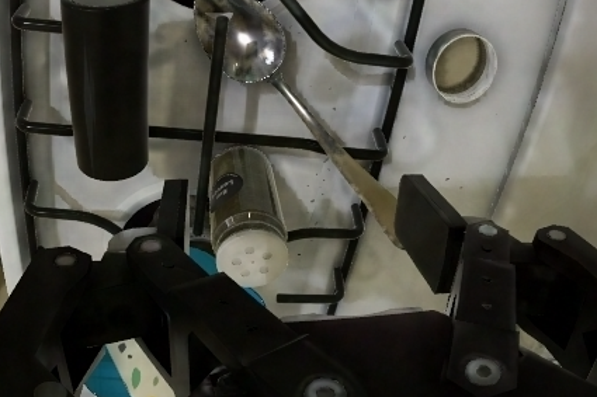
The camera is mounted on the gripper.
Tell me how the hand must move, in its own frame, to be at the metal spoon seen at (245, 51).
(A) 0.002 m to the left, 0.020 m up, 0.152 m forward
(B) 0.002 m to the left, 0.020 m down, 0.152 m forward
A
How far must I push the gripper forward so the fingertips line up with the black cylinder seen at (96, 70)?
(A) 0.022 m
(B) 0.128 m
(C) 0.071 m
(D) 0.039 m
C
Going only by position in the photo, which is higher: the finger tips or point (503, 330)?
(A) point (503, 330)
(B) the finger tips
B
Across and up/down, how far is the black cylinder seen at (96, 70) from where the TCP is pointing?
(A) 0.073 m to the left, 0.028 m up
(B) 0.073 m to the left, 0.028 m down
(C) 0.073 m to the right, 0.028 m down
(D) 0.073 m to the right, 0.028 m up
A
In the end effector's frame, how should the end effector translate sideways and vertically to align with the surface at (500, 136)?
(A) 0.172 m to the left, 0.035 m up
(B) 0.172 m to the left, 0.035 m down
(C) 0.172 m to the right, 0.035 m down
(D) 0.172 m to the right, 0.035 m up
C
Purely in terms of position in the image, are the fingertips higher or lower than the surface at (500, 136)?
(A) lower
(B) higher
A
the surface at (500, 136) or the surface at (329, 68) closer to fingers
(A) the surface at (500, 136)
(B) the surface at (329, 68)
B
